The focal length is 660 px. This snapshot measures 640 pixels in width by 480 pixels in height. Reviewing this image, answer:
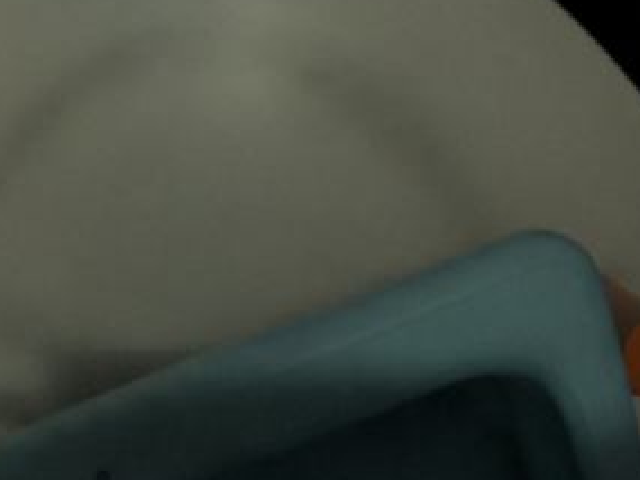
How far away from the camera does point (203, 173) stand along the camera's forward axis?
0.792 ft

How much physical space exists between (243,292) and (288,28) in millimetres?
101

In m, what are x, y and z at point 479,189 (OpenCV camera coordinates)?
(0.061, -0.020, 0.250)

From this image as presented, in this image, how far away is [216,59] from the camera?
0.24 meters

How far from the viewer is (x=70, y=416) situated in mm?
158

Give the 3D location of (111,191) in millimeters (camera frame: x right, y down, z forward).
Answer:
(-78, -19, 240)

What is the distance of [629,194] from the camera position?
25.4cm

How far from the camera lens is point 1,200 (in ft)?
0.78

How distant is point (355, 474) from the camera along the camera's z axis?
0.22 metres

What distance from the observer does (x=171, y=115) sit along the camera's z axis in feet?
0.78

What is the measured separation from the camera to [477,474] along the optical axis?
22.1 cm

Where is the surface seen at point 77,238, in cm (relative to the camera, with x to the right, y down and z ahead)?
(-9.3, -0.1, 24.1)

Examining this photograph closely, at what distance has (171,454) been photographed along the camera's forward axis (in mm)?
151

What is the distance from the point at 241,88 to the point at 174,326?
94 millimetres
